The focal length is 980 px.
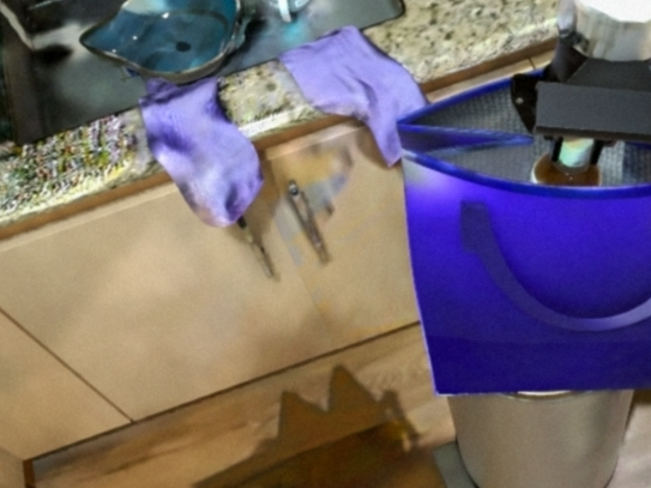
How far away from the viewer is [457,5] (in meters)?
1.200

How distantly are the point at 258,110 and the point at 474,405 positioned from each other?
481 mm

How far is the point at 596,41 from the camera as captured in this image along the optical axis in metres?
0.691

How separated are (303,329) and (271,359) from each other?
0.352 ft

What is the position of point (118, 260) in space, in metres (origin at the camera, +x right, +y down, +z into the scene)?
(-0.286, 0.023, 1.388)

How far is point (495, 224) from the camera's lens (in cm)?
92.6

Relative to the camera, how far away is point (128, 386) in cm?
173.3

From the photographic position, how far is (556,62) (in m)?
0.760

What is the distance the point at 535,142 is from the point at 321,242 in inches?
17.56

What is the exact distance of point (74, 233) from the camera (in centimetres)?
130.4

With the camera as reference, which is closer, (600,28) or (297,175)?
(600,28)

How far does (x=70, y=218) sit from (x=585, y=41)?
0.799 meters

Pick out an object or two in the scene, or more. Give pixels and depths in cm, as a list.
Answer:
- cabinet door (155,273): 144.4 cm
- blue bowl (138,35): 142.9 cm
- rubber glove (212,163): 116.4 cm
- metal trash can (547,473): 146.4 cm

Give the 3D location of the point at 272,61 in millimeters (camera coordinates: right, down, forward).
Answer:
(-65, -225, 1213)

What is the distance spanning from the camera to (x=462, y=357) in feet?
3.679

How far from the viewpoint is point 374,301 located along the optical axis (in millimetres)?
1722

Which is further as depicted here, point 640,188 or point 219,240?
point 219,240
